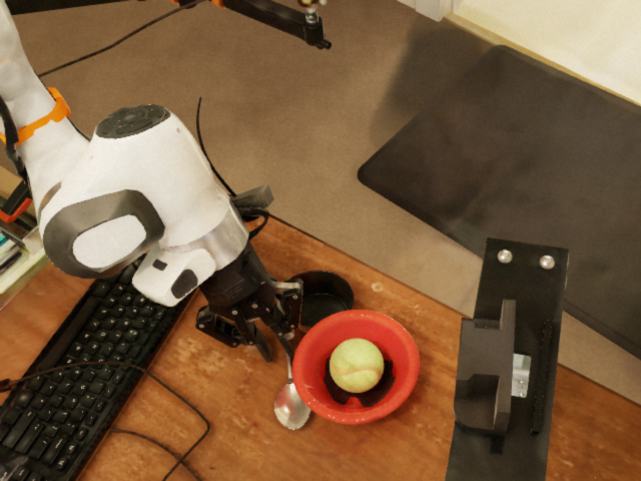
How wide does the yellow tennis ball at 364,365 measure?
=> Edge to edge, the yellow tennis ball at 364,365 spans 6 centimeters.
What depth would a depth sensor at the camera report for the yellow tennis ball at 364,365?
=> Relative to the camera, the yellow tennis ball at 364,365 sits at a depth of 91 centimeters.
